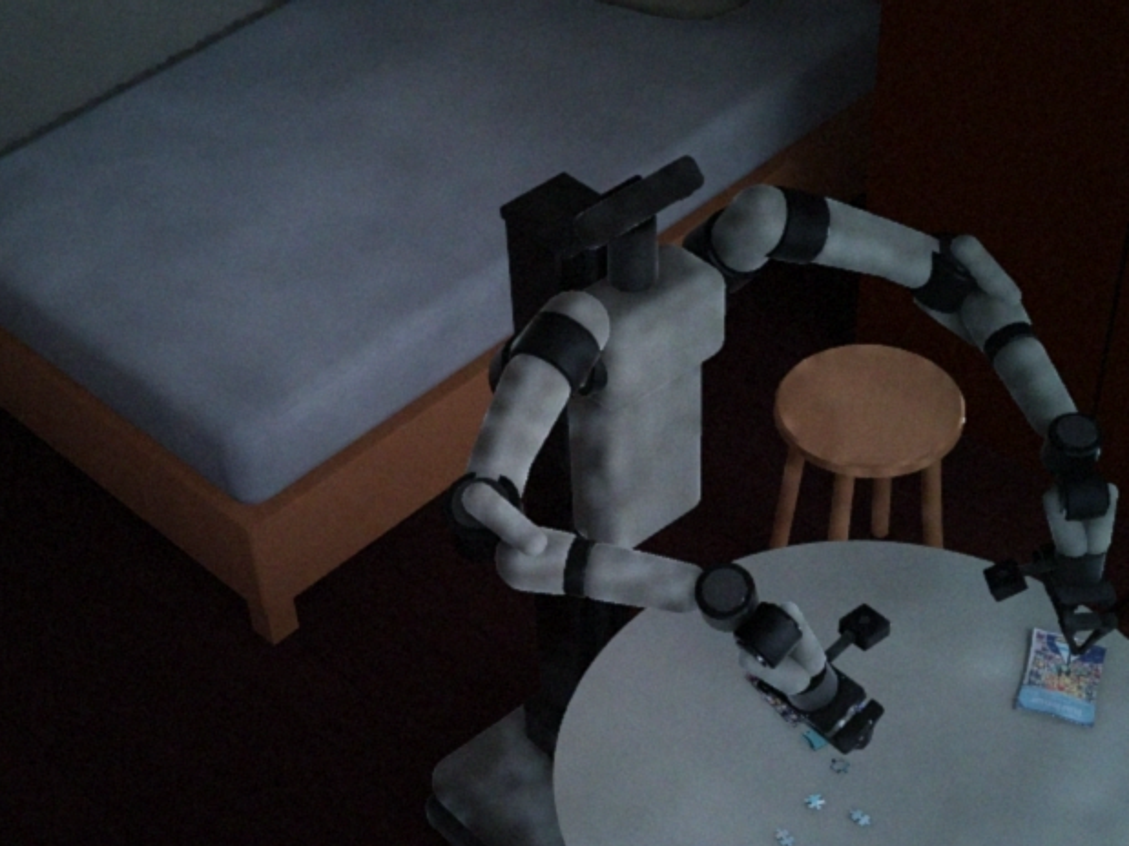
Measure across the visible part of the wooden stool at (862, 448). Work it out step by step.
Real span ≈ 25.0 cm
Edges: (789, 446), (946, 452)
Span in pixels = sqrt((946 - 789)^2 + (452 - 446)^2) = 157 px
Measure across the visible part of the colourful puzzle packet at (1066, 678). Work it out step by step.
Real span ≈ 8.8 cm
Edges: (1026, 668), (1097, 686)
Span in pixels = sqrt((1097 - 1026)^2 + (686 - 668)^2) = 73 px
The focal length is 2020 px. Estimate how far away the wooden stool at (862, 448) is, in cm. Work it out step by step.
Depth = focal length * real span / span in pixels = 2020 * 25.0 / 157 = 321.7 cm
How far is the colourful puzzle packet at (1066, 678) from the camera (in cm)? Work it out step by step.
Depth = focal length * real span / span in pixels = 2020 * 8.8 / 73 = 243.5 cm
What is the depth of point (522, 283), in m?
2.58
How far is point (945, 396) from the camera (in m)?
3.35
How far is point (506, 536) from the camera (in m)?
2.17
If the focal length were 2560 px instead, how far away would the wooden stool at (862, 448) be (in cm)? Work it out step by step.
Depth = focal length * real span / span in pixels = 2560 * 25.0 / 157 = 407.6 cm
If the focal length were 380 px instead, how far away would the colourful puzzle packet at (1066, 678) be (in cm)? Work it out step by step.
Depth = focal length * real span / span in pixels = 380 * 8.8 / 73 = 45.8 cm
